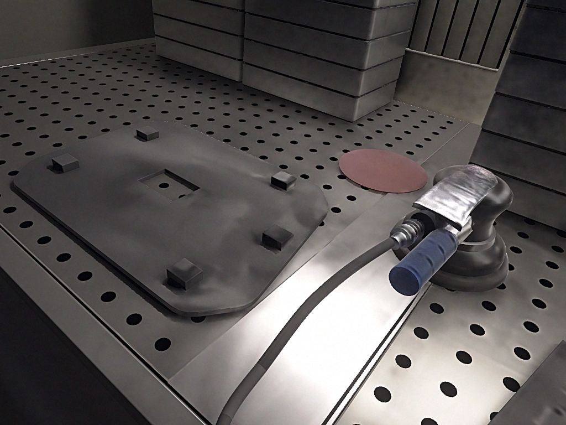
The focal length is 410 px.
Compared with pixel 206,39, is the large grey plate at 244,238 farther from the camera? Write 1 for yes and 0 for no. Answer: 0
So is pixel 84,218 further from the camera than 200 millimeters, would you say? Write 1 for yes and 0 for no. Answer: 1
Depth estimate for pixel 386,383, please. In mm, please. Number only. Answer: 291
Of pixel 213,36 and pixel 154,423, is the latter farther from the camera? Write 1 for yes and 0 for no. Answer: 0
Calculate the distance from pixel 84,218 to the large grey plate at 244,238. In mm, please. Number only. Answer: 162
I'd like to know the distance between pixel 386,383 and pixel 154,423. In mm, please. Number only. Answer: 159
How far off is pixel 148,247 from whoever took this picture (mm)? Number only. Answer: 379
